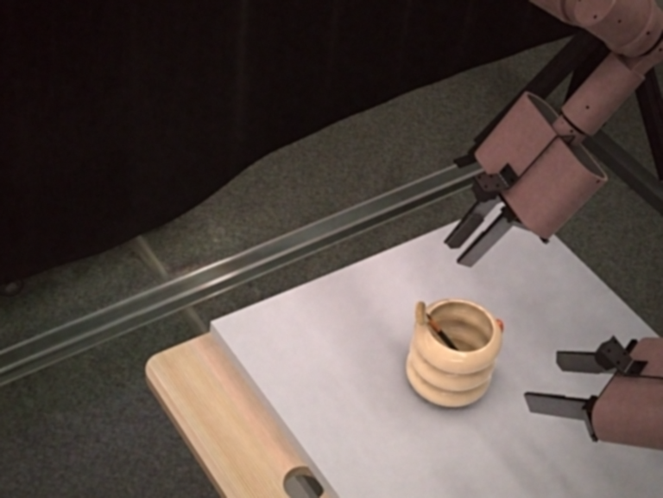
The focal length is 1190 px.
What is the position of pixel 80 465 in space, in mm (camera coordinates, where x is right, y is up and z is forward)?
(-437, -376, 2064)

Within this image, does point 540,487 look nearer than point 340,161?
Yes

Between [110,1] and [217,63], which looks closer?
[110,1]

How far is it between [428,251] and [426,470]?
1.171 ft

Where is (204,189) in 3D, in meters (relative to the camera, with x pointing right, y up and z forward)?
(-0.271, 0.126, 2.521)

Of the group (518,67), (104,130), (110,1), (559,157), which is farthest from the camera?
(518,67)

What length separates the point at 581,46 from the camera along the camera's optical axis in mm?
2597

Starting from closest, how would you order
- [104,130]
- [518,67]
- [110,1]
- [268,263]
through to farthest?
[110,1] → [104,130] → [268,263] → [518,67]

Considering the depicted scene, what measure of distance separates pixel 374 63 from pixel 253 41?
0.406m

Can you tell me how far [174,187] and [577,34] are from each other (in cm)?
94.6

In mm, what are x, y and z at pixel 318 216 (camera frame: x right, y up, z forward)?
(-27, 70, 2562)

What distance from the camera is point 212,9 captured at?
2.213 meters

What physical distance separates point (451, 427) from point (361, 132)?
144.4cm

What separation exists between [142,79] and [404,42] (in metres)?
0.786

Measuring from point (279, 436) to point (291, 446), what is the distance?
0.066 ft

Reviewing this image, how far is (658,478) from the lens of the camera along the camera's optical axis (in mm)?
1396

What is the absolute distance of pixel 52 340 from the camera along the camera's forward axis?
219.9cm

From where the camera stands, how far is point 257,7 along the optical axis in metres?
2.368

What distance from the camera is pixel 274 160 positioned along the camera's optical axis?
267.4 cm

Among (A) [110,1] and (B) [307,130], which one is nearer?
(A) [110,1]

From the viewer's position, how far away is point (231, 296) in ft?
7.795

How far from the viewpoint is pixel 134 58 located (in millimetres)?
2147

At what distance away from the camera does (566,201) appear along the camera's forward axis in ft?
4.285
